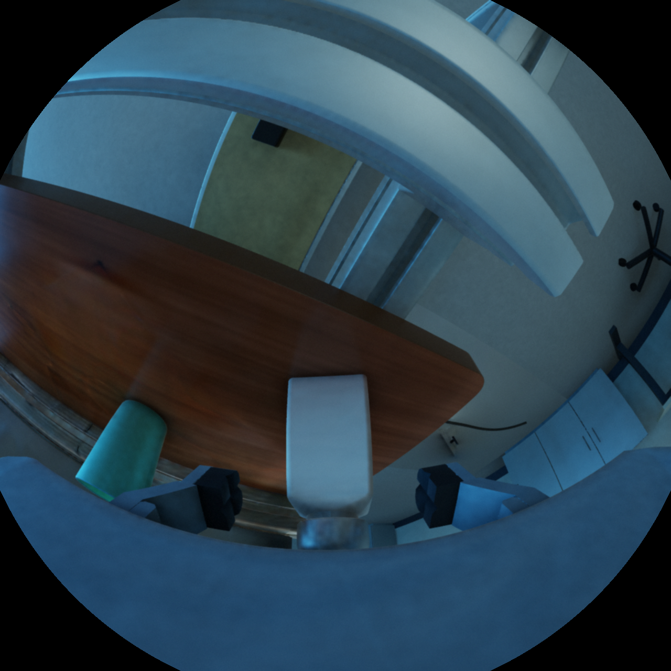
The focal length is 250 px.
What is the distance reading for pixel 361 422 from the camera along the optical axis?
0.094 metres

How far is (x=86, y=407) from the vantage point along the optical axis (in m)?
0.138

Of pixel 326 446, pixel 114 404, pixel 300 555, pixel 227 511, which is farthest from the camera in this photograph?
pixel 114 404

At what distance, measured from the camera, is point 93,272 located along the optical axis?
0.077 metres

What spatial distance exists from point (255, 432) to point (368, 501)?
0.301 ft

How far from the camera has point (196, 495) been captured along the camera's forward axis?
60 millimetres

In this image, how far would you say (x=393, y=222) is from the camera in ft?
0.306

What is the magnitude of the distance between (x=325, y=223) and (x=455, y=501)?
0.683 metres

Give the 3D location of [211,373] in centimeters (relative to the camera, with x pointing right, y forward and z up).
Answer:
(-6.0, 11.3, -1.8)

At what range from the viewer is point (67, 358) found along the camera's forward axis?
0.348 ft

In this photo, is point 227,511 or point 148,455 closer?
point 227,511

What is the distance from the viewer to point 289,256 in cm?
68.2

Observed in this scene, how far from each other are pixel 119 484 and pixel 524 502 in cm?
17.1

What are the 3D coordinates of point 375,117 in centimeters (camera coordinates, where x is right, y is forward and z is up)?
(0.6, 3.0, 3.5)

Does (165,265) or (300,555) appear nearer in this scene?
(300,555)

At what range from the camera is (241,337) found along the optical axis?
10.1 centimetres

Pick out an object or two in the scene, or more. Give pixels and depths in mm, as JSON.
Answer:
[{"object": "turquoise cup", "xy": [114, 474], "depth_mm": 84}]

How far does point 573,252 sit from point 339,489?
0.323ft
